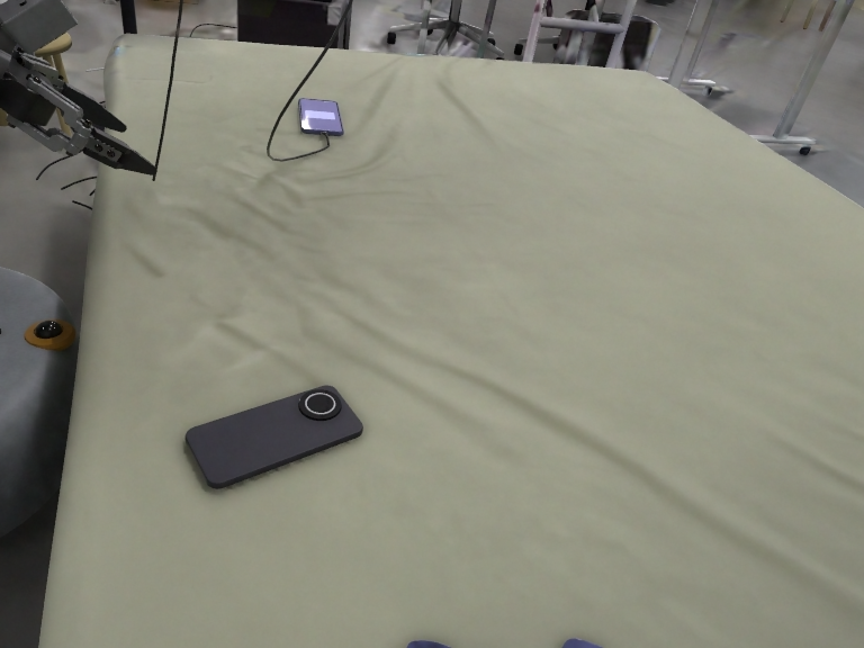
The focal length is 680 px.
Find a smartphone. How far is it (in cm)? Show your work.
Location: (316, 119)
Opposite edges: (299, 115), (340, 118)
Span in pixels = √((340 - 299)² + (118 - 115)²) = 41 px
Physical span ≈ 8.1 cm
Depth = focal length · physical span / span in pixels = 680 · 8.1 / 41 = 134.3 cm
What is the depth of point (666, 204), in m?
1.303
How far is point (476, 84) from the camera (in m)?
1.712
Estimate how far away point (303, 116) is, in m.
1.345
